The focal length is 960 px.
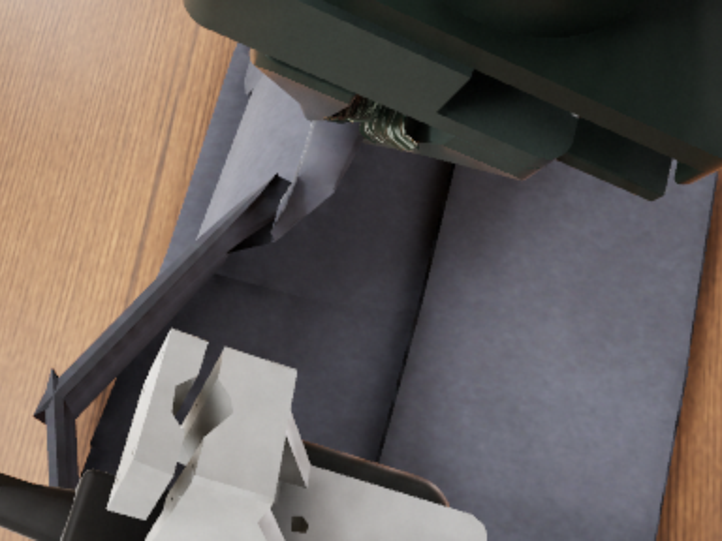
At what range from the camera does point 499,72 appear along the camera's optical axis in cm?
14.9

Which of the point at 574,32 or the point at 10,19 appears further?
the point at 10,19

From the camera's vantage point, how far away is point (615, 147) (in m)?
0.173

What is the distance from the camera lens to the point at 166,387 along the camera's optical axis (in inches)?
4.63

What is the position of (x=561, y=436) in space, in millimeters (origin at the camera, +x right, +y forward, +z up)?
(62, 300, -52)

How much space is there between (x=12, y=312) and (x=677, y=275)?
8.67 inches

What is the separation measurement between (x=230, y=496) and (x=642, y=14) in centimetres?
10.0

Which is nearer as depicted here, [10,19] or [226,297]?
[226,297]

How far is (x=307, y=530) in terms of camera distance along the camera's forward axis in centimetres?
14.0

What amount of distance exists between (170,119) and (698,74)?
0.224 m

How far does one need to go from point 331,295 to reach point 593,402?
9.0cm

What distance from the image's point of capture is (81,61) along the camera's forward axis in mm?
348

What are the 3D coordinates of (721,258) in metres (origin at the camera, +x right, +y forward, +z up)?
(0.122, 0.328, 0.004)

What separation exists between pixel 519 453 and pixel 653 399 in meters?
0.046

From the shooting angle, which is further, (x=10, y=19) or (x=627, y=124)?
(x=10, y=19)

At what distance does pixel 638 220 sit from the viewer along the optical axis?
0.322 m

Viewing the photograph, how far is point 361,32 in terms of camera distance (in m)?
0.146

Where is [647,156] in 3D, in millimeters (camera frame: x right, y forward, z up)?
(52, 175, 21)

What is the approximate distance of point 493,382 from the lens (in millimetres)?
305

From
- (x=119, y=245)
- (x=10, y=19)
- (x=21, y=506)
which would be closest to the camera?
(x=21, y=506)

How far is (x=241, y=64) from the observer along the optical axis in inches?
13.24

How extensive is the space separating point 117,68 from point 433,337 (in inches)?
5.92

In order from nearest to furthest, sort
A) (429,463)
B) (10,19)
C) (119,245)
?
(429,463) → (119,245) → (10,19)
